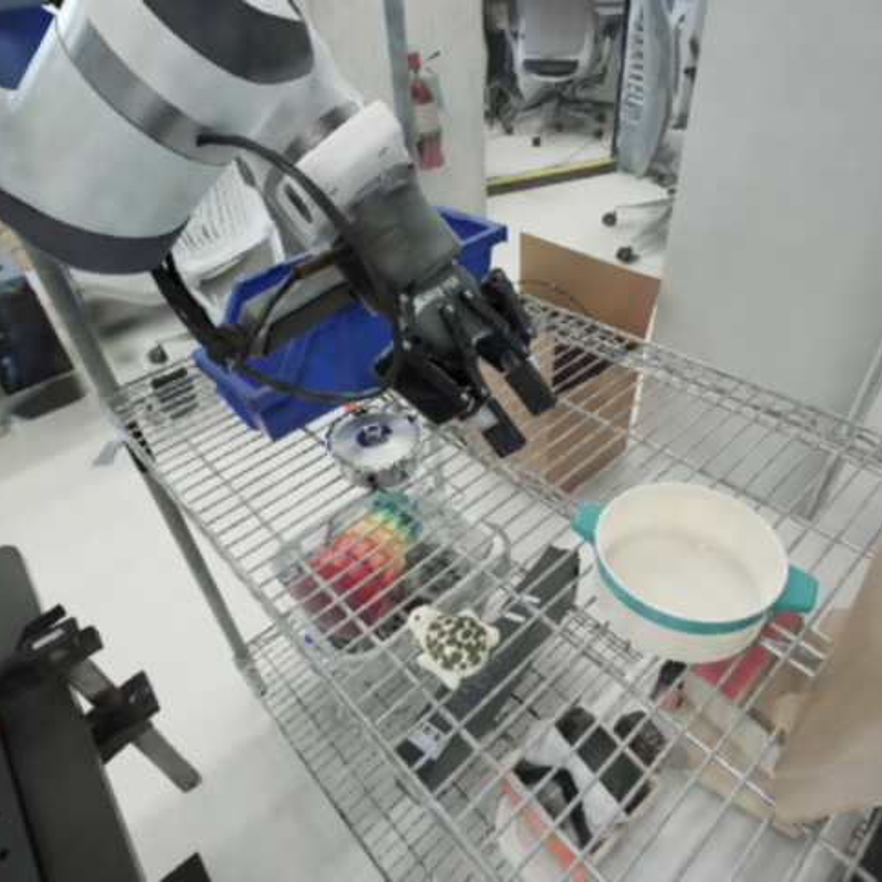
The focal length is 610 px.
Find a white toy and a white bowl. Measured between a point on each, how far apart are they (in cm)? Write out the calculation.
White toy: at (441, 636), depth: about 42.3 cm
White bowl: at (730, 577), depth: about 46.9 cm
Offset across the image: about 22.6 cm
Depth offset = 46.9 - 42.3 = 4.6 cm
Distance = sqrt(offset across the image^2 + depth offset^2) = sqrt(22.6^2 + 4.6^2) = 23.1 cm
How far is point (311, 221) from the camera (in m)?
0.34
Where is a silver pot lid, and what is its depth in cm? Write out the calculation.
Pixel: (384, 443)
Opposite edges: (325, 438), (424, 438)
Size in pixels = 424 - 325 = 99 px
Real size: about 9.8 cm
Distance from the camera = focal length * real size / size in pixels = 610 * 9.8 / 99 = 60.4 cm
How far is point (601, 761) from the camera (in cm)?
70.5
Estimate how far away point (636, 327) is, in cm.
145.9
